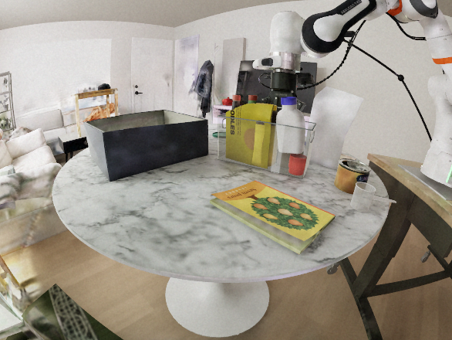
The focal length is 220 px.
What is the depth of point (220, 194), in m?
0.40
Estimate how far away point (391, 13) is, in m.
0.39
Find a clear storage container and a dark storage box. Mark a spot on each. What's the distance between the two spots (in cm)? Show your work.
Clear storage container: pixel (278, 151), depth ~ 51.9 cm
Dark storage box: pixel (142, 147), depth ~ 48.5 cm
Gap across the image ~ 32.8 cm
Depth gap = 51.9 - 48.5 = 3.4 cm
Distance = sqrt(gap across the image**2 + depth gap**2) = sqrt(32.8**2 + 3.4**2) = 33.0 cm
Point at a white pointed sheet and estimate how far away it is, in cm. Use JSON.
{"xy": [332, 123], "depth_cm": 56.3}
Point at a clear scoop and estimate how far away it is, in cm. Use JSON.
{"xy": [362, 201], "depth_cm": 37.1}
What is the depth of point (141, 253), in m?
0.26
